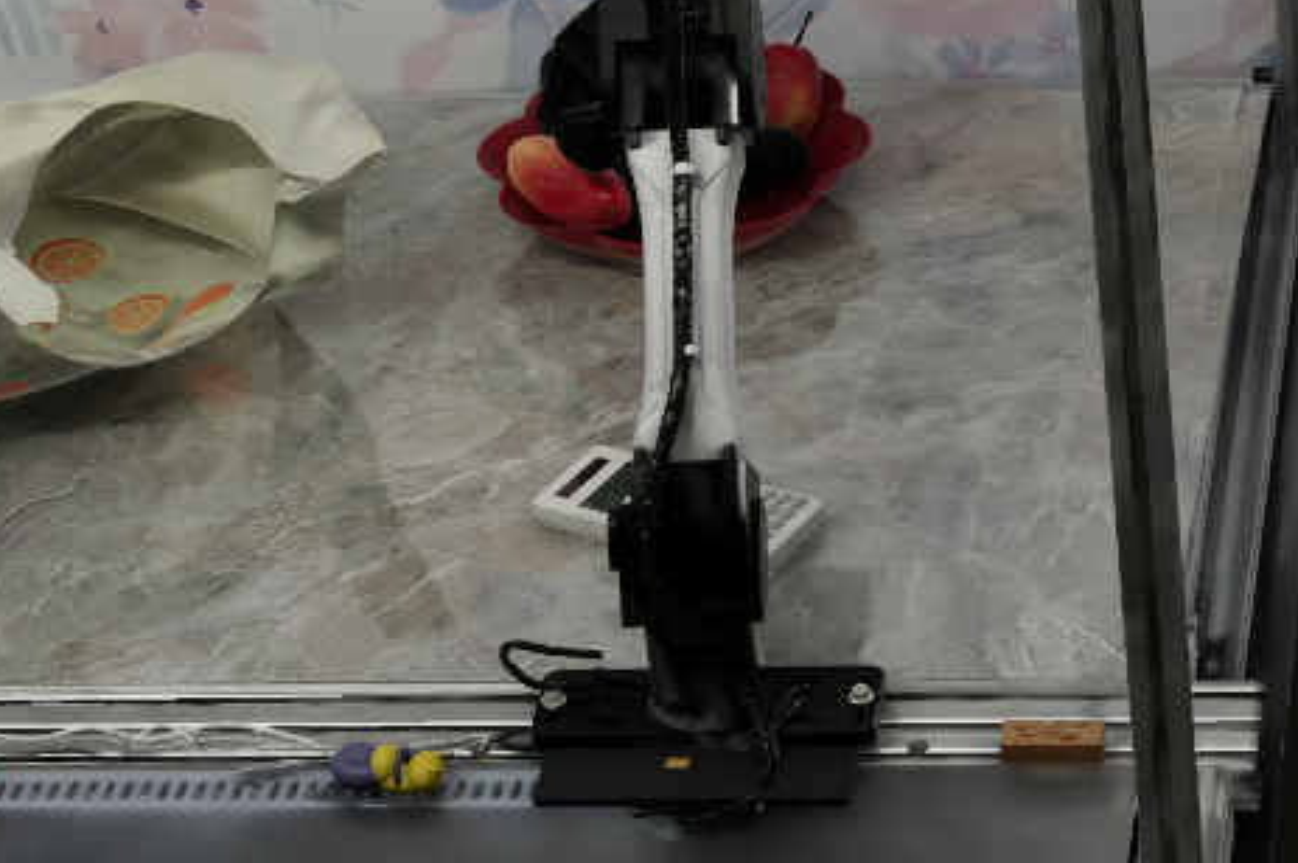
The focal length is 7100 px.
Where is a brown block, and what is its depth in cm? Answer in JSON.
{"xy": [1047, 741], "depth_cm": 402.4}
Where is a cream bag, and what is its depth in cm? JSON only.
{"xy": [102, 256], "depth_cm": 467.4}
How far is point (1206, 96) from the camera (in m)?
4.676
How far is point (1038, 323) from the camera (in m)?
4.448
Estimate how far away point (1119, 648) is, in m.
4.125
